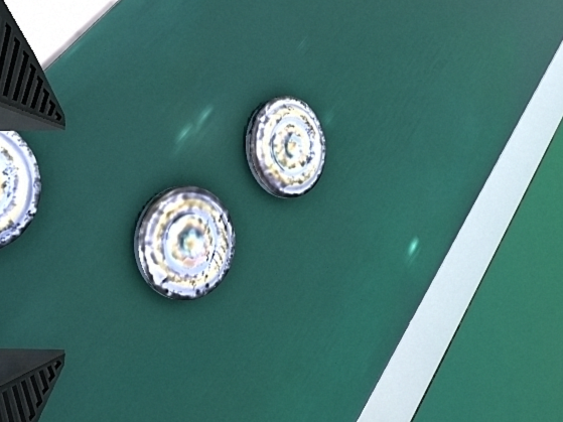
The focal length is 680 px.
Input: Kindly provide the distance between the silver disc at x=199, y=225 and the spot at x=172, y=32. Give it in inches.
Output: 3.2 inches
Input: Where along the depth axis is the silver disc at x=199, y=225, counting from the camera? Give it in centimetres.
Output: 28.0 centimetres
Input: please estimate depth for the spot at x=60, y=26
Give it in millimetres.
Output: 248 millimetres
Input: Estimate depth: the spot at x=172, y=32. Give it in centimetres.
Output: 28.1 centimetres
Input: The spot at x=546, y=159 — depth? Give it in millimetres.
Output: 483 millimetres
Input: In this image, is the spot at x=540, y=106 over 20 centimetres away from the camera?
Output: Yes
